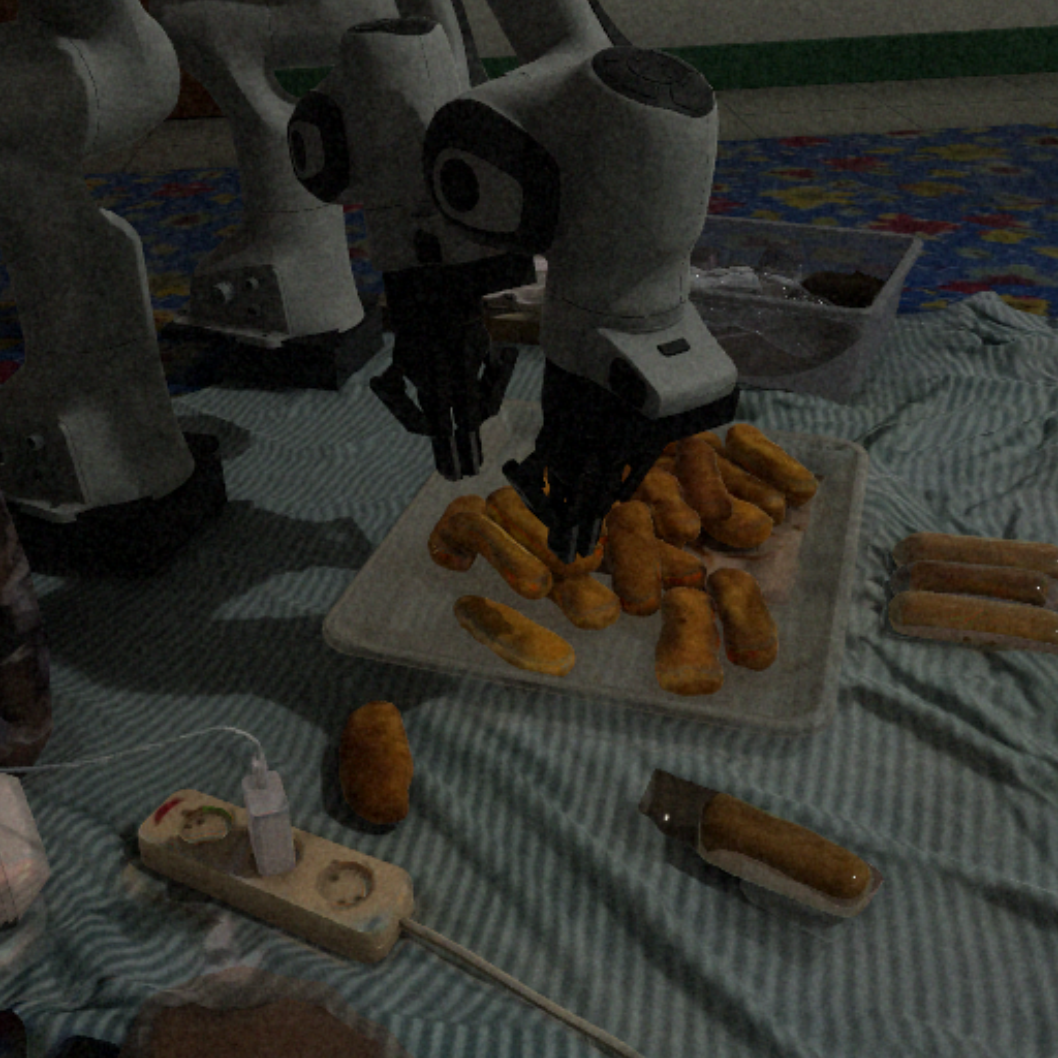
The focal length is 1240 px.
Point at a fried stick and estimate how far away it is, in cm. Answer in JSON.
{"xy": [815, 879], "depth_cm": 71.8}
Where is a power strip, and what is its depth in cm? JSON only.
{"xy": [323, 899], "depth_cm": 72.9}
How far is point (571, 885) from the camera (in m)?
0.764
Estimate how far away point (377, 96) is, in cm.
89.7
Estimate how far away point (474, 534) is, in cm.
105.0
